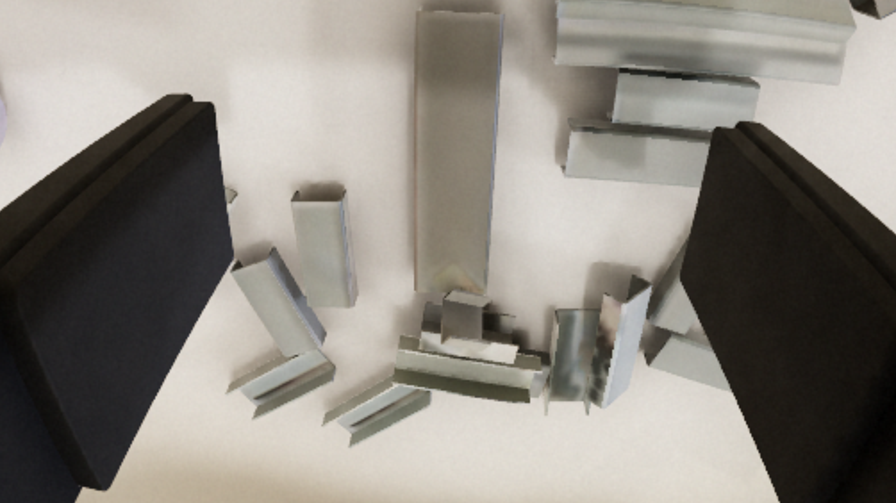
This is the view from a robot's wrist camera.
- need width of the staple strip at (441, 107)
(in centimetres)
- It's about 1.3 centimetres across.
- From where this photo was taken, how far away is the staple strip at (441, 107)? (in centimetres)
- The camera is 9.5 centimetres from the staple strip at (441, 107).
